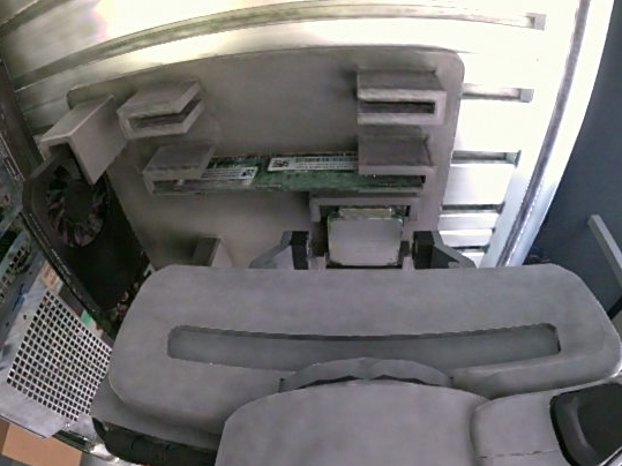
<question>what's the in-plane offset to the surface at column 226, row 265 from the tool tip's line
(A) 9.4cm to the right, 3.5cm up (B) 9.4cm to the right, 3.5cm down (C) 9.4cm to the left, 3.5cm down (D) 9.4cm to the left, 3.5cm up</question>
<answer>(C)</answer>
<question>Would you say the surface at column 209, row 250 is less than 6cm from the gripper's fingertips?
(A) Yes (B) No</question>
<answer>(B)</answer>
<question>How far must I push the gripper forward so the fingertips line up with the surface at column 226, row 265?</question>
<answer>1.8cm</answer>
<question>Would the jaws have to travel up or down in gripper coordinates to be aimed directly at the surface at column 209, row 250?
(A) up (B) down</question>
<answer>(B)</answer>
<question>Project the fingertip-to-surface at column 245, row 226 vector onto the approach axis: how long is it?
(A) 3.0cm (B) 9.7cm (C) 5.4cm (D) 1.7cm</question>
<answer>(D)</answer>
